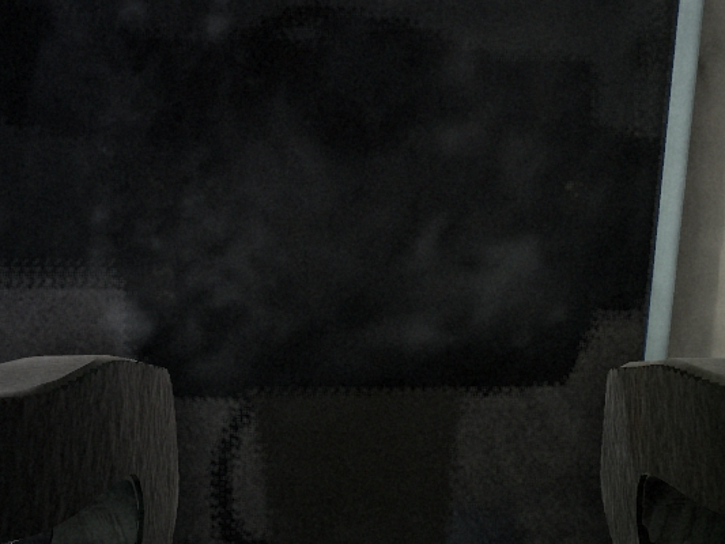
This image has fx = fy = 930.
> Estimate the distance that separates the light blue phone case near (680, 121) and the surface at (56, 49). Round it.
6 centimeters
> I need to know: is the light blue phone case near (680, 121) nearer the camera than the surface at (702, 516) is? Answer yes or no.
no
> If you measured straight from the surface at (257, 21) to the surface at (366, 355) with a ruler, what would you get? Round it.
4 centimeters
> If you measured from the camera, would the surface at (641, 476) or the surface at (131, 339) be closer?
the surface at (641, 476)
> camera to the surface at (318, 367) distance pls
Round it.
10 centimeters
